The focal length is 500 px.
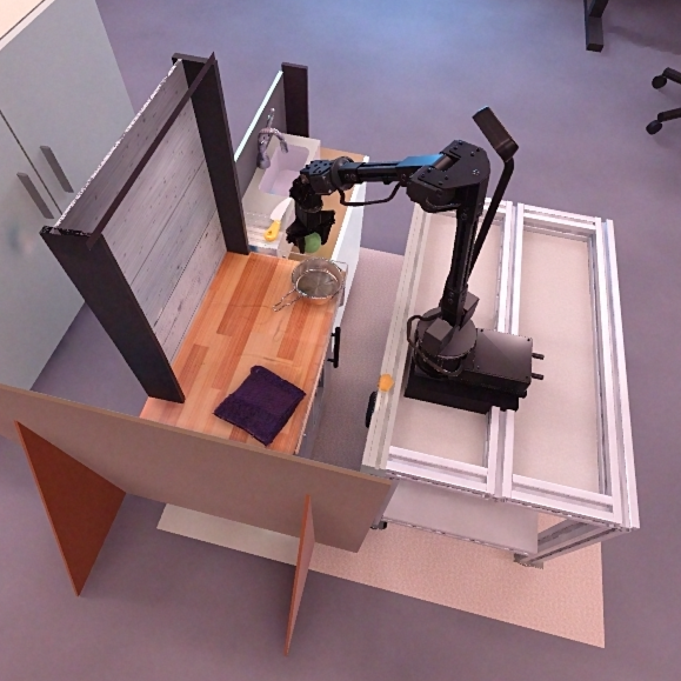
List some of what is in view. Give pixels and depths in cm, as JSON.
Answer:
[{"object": "purple folded cloth", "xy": [256, 416], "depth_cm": 81.1}]

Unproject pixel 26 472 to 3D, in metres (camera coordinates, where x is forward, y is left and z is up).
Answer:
(1.271, 0.794, -0.332)

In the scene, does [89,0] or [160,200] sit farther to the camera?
[89,0]

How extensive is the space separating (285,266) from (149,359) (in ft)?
1.176

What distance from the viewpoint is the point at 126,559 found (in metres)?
1.178

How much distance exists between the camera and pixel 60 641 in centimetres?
109.1

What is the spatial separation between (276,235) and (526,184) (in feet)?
4.213

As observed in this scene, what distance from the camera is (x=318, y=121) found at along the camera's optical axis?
6.664ft

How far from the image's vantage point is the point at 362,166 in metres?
0.699

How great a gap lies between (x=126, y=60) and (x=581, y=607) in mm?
2607

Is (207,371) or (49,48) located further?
(49,48)

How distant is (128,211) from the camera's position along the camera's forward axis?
2.052 ft

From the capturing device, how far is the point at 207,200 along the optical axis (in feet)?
2.795

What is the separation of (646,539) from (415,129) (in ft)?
5.329

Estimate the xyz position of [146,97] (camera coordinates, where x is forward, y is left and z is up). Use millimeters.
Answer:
(2073, 811, 1018)

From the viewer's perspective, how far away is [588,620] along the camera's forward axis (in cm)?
114.8

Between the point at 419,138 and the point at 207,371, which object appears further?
the point at 419,138

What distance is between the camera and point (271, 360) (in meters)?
0.877
